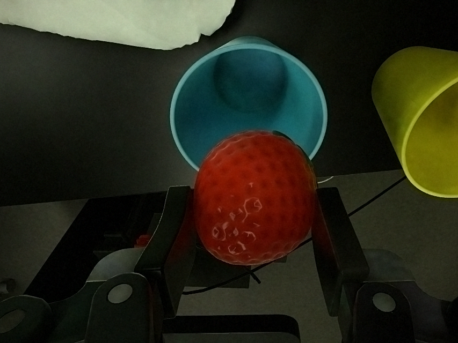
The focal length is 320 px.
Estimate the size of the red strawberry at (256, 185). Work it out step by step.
Physical span ≈ 4.5 cm
Edge pixels: (256, 130), (256, 264)
Span in pixels = 264 − 130 = 134 px
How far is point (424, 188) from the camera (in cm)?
18.2
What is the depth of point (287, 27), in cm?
21.7
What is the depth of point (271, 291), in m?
1.529
